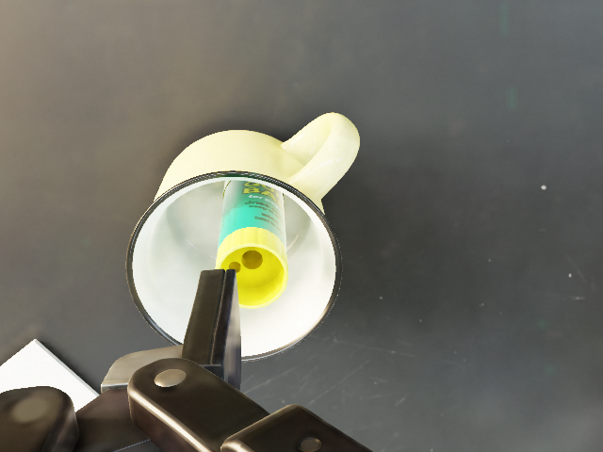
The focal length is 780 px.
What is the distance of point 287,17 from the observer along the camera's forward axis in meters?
0.393

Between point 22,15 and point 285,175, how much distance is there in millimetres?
156

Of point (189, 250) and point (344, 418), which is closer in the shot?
point (189, 250)

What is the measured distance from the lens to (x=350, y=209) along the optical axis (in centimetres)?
43.6

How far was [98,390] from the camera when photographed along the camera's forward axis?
1.557 ft

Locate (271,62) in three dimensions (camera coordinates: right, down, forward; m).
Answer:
(-0.015, -0.084, 0.402)

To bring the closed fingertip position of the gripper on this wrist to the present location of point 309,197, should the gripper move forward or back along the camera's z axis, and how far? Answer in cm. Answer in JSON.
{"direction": "forward", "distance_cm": 17.9}

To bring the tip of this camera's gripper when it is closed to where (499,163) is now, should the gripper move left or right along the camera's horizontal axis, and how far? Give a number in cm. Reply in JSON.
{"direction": "right", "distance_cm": 8.0}

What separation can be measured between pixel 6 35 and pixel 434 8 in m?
0.215

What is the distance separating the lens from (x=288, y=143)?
398 millimetres

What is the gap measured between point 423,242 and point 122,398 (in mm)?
342

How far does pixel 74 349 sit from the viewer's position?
0.463 meters

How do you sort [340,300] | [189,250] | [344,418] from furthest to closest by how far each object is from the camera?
1. [344,418]
2. [340,300]
3. [189,250]

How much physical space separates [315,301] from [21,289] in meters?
0.183

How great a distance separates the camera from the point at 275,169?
0.357m

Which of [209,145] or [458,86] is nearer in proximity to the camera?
[209,145]

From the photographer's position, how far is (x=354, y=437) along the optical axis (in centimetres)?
49.7

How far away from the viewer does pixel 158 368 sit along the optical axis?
11.5 cm

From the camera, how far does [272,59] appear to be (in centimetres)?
40.1

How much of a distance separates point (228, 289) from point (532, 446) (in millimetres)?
418

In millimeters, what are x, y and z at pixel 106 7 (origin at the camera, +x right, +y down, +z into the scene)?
(-96, -108, 387)

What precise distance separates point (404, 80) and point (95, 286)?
207 millimetres

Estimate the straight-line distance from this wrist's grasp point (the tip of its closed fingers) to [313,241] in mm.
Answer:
233

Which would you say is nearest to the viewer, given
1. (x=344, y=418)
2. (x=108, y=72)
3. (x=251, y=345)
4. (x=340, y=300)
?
(x=251, y=345)

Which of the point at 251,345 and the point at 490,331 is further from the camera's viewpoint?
the point at 490,331

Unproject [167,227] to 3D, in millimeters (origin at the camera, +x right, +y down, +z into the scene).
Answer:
(-71, 1, 415)

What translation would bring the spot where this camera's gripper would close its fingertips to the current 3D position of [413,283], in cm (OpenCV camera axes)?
(3.6, 2.2, 28.4)
